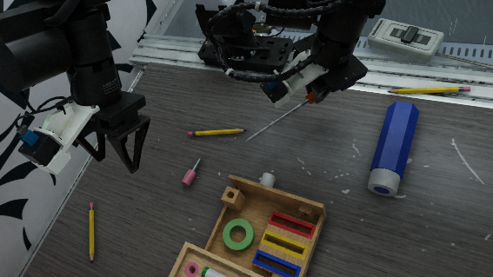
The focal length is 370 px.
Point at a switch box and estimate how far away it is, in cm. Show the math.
Location: (393, 33)
Endpoints: (372, 29), (438, 48)
Apparent span = √((438 - 372)² + (48 - 29)²) = 69 px
Physical span ≈ 11.5 cm
Depth = focal length × physical span / apparent span = 370 × 11.5 / 69 = 61.7 cm
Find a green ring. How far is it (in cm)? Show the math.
Location: (237, 223)
Endpoints: (222, 235), (255, 235)
Apparent span = 255 - 222 = 33 px
Physical span ≈ 5.2 cm
Depth = focal length × physical span / apparent span = 370 × 5.2 / 33 = 58.3 cm
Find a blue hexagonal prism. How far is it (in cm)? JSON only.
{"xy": [386, 156], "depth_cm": 54.1}
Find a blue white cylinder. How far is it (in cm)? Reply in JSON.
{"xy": [389, 180], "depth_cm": 52.4}
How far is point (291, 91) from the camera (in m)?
0.522
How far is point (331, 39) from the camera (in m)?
0.475
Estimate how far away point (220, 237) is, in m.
0.594
